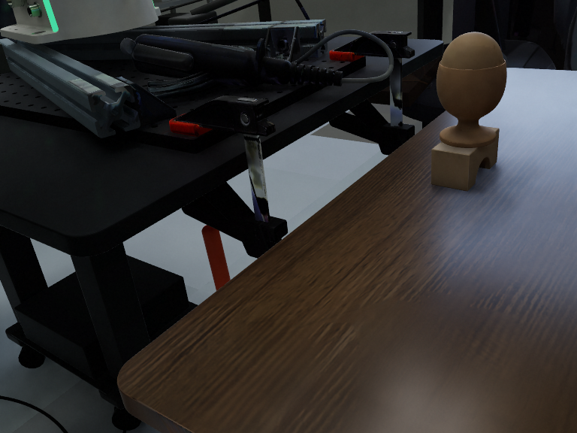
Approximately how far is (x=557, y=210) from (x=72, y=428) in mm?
1115

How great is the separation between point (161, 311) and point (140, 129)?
0.803 metres

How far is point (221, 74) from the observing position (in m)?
0.578

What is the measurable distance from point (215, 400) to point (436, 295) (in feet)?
0.431

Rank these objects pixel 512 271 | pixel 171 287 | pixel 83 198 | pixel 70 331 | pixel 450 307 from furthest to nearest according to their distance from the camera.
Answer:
1. pixel 171 287
2. pixel 70 331
3. pixel 83 198
4. pixel 512 271
5. pixel 450 307

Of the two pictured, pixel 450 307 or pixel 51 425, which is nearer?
pixel 450 307

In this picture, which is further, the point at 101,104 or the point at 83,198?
the point at 101,104

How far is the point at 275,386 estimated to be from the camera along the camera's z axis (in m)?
0.255

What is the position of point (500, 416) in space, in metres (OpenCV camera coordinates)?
(0.087, 0.082, 0.227)

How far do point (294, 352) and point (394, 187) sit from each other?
194 millimetres

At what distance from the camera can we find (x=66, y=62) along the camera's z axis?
611 mm

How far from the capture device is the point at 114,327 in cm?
102.6

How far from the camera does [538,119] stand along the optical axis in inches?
20.75

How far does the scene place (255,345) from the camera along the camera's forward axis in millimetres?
281

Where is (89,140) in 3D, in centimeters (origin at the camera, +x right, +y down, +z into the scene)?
(-19.2, -7.3, 53.2)

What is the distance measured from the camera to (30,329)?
1.225 metres

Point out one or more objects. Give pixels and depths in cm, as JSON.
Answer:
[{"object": "wooden arch block", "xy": [460, 168], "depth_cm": 40.2}, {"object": "wooden egg cup", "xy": [469, 92], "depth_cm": 38.1}]

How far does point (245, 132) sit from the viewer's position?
1.457 feet
